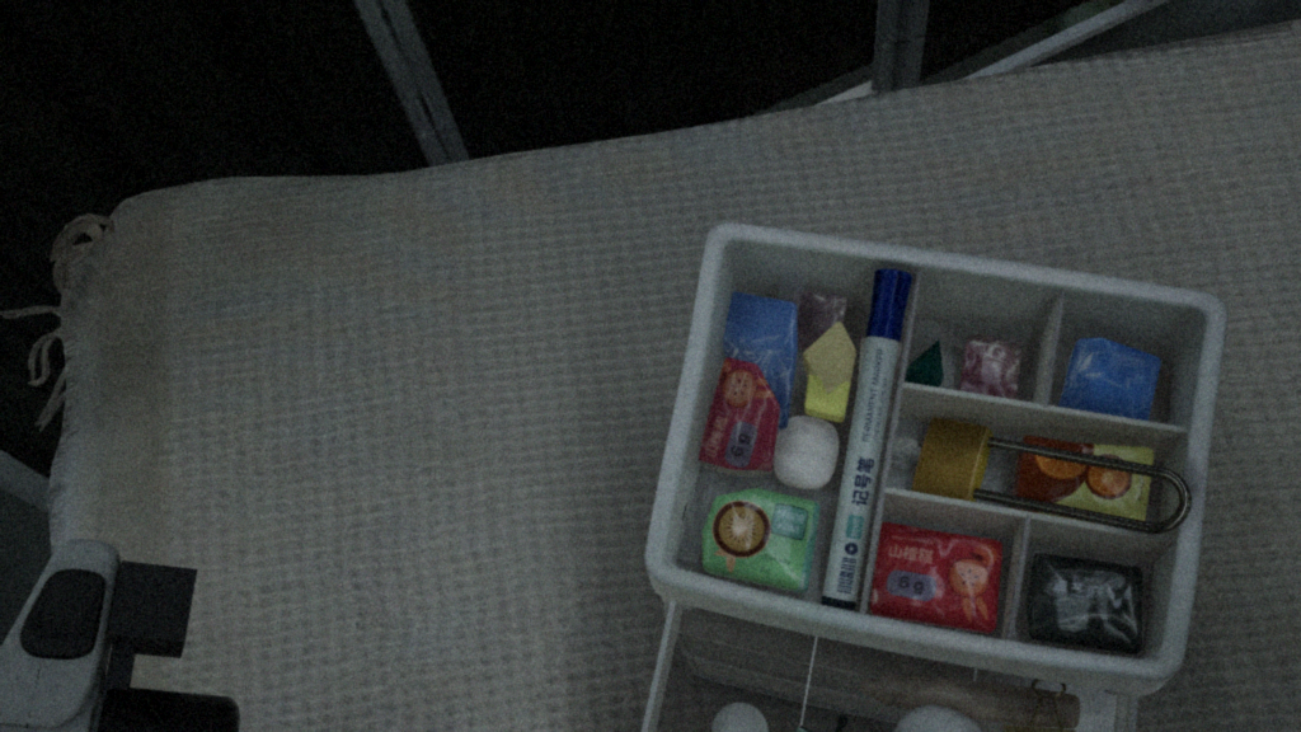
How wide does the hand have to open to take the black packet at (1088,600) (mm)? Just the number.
45
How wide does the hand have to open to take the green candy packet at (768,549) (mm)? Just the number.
40
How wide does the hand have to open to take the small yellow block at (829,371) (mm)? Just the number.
21
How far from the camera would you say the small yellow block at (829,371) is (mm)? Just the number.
583
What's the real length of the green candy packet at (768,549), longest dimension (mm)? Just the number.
58
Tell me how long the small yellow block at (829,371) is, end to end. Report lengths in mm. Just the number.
42
